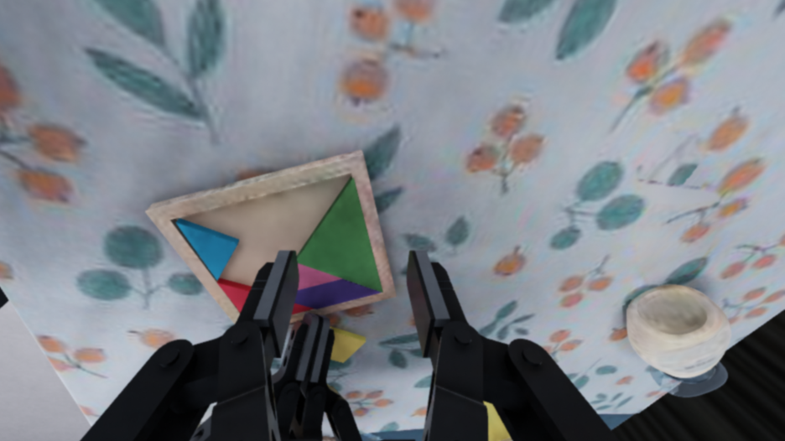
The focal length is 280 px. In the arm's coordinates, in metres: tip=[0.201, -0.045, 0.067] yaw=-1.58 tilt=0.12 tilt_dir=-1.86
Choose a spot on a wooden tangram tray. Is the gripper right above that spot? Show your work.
Wooden tangram tray: pixel (293, 199)
Spot straight below the gripper: (345, 215)
Offset right in the image ≈ -0.028 m
Offset up in the image ≈ 0.010 m
Image right, in the arm's axes = (cos(yaw), sin(yaw)) = (cos(-1.58), sin(-1.58)) = (-0.009, -1.000)
Image up, in the arm's axes = (-sin(yaw), cos(yaw)) = (1.000, -0.009)
Move = offset right × image right + offset up × image up = -0.028 × (-0.009, -1.000) + 0.010 × (1.000, -0.009) = (0.010, 0.028) m
New position = tip + move = (0.201, -0.045) + (0.010, 0.028) = (0.211, -0.017) m
Length of the move = √(0.010² + 0.028²) = 0.030 m
Lined up (within 0.02 m)? 0.030 ≥ 0.02, so no
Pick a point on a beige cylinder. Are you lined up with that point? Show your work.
Beige cylinder: pixel (669, 344)
Spot straight below the gripper: (345, 215)
Offset right in the image ≈ 0.261 m
Offset up in the image ≈ -0.128 m
Image right, in the arm's axes = (cos(yaw), sin(yaw)) = (cos(-1.58), sin(-1.58)) = (-0.009, -1.000)
Image up, in the arm's axes = (-sin(yaw), cos(yaw)) = (1.000, -0.009)
Move = offset right × image right + offset up × image up = 0.261 × (-0.009, -1.000) + (-0.128) × (1.000, -0.009) = (-0.130, -0.260) m
New position = tip + move = (0.201, -0.045) + (-0.130, -0.260) = (0.071, -0.305) m
Length of the move = √((-0.130)² + (-0.260)²) = 0.291 m
Lined up (within 0.02 m)? 0.291 ≥ 0.02, so no
